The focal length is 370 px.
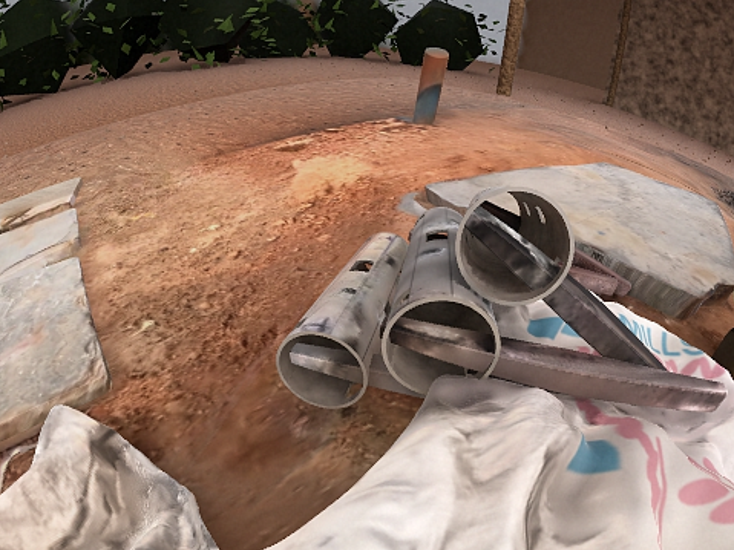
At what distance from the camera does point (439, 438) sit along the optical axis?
133mm

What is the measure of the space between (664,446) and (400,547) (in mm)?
121

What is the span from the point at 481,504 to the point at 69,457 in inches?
9.41

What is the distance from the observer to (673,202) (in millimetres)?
472

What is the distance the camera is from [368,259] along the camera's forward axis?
338 mm

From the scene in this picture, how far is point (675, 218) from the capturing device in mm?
429

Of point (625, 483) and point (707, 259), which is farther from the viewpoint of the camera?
point (707, 259)

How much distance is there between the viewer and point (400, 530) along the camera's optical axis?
0.309ft

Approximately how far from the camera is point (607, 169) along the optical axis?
0.59 meters

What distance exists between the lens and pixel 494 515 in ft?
0.32

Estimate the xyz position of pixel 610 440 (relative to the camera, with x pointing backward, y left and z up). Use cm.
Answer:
(-12.9, -10.5, -7.5)

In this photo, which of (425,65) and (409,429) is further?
(425,65)

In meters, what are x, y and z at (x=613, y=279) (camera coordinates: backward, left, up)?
(-0.337, -0.261, -0.009)

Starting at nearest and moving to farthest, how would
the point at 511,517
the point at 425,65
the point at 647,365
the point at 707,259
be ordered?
the point at 511,517, the point at 647,365, the point at 707,259, the point at 425,65

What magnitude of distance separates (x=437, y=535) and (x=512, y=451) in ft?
0.14

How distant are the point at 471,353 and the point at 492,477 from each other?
8.0 centimetres

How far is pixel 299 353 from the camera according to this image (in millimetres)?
244
